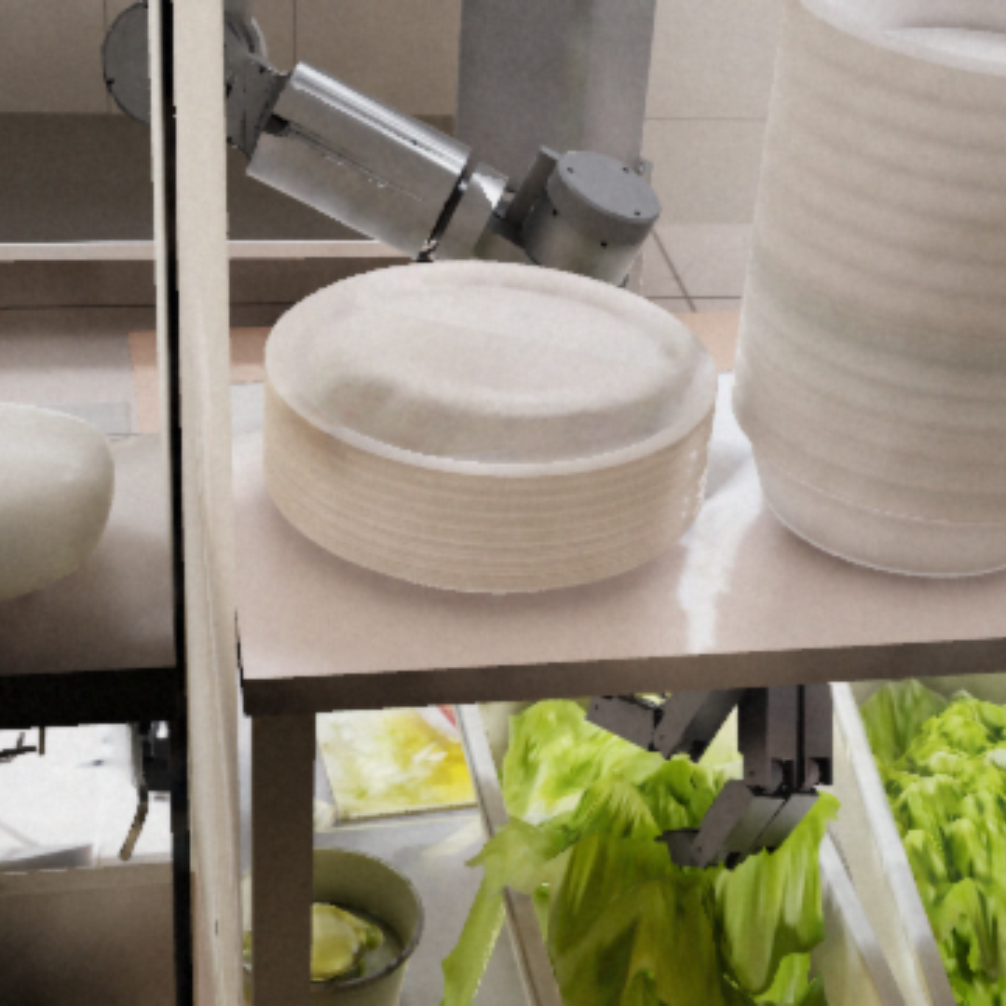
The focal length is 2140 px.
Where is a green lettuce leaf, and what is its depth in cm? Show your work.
Position in the image: (579, 856)
Endpoints: (508, 824), (570, 953)
Apparent size = √((570 − 508)² + (953 − 824)²) = 143 px
True size ≈ 7.8 cm
Depth = focal length × true size ÷ apparent size = 2140 × 7.8 ÷ 143 = 116.7 cm
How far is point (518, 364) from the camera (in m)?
0.92
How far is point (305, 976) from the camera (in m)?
0.94
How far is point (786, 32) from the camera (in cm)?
85.1
